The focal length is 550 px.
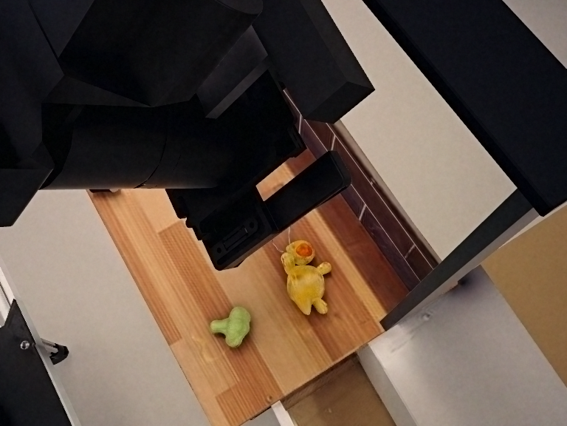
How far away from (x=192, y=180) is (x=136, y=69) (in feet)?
0.30

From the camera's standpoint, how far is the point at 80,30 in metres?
0.17

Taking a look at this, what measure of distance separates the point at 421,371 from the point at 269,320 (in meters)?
0.17

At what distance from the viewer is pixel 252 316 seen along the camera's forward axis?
58.1 centimetres

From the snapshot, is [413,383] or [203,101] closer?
[203,101]

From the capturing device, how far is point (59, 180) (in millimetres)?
221

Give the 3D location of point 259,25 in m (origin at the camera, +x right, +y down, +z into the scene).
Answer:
(-0.011, -0.083, 0.245)

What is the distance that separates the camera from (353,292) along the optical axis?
59.2cm

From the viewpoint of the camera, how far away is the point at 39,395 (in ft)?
1.75

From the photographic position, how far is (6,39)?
195 millimetres

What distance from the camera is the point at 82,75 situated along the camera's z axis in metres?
0.18

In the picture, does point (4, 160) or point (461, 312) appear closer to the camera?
point (4, 160)

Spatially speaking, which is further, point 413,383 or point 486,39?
point 413,383

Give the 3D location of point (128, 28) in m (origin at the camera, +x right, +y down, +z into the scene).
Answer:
(-0.052, -0.062, 0.185)

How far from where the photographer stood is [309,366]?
1.852 feet

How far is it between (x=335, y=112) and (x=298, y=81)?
0.85 inches

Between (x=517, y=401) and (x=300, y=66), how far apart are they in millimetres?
484

